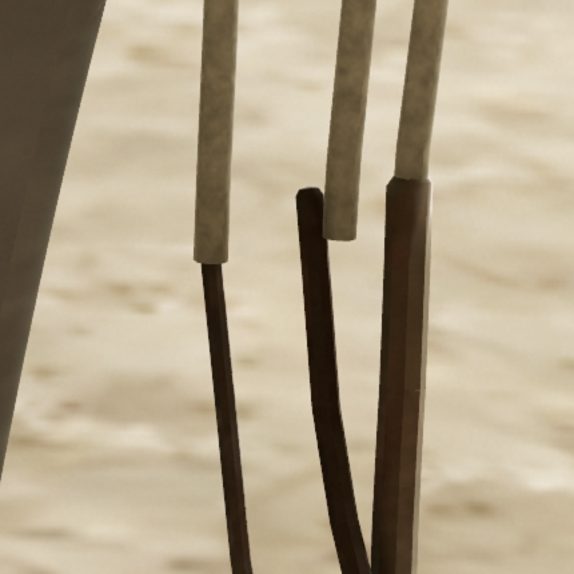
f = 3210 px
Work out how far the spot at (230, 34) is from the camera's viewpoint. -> 21.4 inches
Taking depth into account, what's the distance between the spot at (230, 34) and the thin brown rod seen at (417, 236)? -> 2.0 inches
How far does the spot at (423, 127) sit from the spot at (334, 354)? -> 1.7 inches
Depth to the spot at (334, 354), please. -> 22.0 inches
